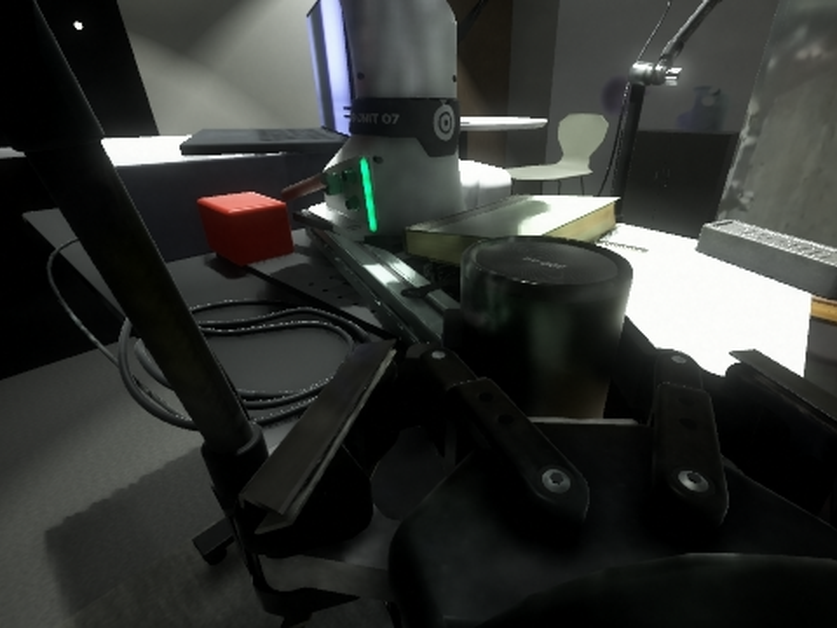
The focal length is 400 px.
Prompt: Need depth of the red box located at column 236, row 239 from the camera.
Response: about 0.47 m

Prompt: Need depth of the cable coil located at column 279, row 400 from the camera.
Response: about 0.27 m

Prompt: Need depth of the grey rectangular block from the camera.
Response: about 0.34 m

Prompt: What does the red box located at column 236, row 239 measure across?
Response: about 0.11 m

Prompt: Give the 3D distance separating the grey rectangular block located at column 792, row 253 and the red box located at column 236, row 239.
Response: about 0.56 m

